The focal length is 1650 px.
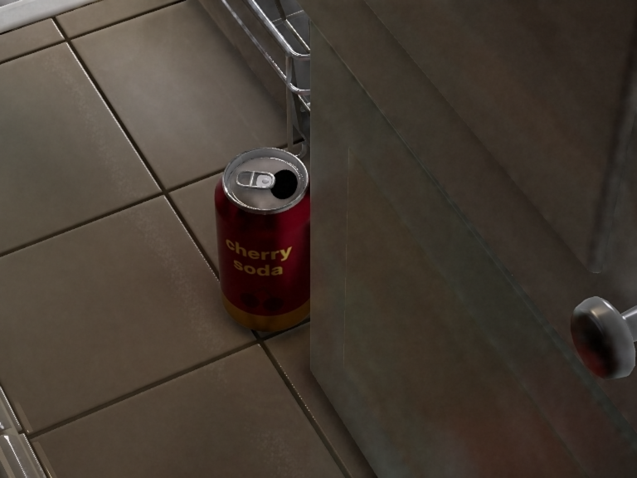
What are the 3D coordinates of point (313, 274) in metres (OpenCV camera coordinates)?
(-0.003, 0.021, 0.993)

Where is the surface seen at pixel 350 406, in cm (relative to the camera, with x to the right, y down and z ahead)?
(2.0, 10.4, 102.1)

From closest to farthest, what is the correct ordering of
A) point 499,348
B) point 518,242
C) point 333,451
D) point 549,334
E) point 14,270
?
point 518,242
point 549,334
point 499,348
point 333,451
point 14,270

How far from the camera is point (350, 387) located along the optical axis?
1007 millimetres

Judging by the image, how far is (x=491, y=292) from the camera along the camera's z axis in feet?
2.471

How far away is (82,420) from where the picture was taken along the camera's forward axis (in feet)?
3.487

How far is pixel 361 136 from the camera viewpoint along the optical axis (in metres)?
0.836

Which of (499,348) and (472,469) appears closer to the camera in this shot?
(499,348)

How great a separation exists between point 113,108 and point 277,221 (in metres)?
0.275

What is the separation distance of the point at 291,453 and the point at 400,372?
164 mm

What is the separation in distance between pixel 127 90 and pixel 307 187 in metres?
0.281

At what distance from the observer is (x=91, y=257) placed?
1152 mm

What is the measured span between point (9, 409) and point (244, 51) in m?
0.322

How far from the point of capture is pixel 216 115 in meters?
1.243

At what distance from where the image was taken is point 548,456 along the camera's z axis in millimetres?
758

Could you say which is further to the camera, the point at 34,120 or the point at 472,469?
the point at 34,120

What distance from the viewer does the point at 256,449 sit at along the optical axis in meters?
1.049
